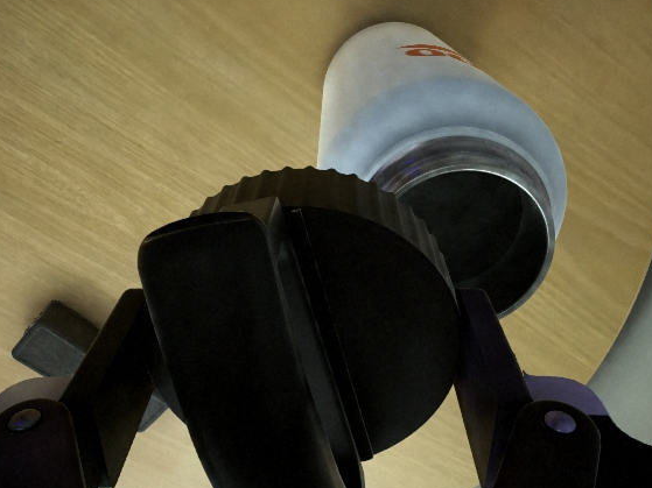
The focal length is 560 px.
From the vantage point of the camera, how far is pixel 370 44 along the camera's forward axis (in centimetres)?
28.8

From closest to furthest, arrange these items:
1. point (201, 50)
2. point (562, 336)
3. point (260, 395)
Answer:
1. point (260, 395)
2. point (201, 50)
3. point (562, 336)

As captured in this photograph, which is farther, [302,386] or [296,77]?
[296,77]

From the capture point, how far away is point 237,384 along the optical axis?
6.8cm

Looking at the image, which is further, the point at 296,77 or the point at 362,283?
the point at 296,77

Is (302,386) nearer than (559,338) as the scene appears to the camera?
Yes

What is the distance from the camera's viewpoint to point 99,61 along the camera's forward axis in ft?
1.21

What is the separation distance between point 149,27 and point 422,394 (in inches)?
12.62

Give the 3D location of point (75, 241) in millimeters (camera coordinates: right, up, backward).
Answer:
(-191, 2, -428)

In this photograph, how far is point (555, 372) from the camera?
0.48 meters

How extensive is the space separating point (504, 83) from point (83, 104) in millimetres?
283

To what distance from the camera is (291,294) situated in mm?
104

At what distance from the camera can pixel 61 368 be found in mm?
447

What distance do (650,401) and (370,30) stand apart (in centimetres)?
35.1

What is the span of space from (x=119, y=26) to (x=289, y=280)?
319mm

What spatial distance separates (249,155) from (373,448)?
0.29 m

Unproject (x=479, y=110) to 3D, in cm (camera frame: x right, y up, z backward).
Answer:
(4.8, 4.2, -17.6)

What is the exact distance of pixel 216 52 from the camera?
36.5 cm

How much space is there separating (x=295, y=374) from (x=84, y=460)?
45mm

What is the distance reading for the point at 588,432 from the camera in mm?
82

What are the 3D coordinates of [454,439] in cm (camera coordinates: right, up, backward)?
(11.8, -18.1, -51.7)

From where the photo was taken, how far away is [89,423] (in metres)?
0.09

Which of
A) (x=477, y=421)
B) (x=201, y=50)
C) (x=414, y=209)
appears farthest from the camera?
(x=201, y=50)
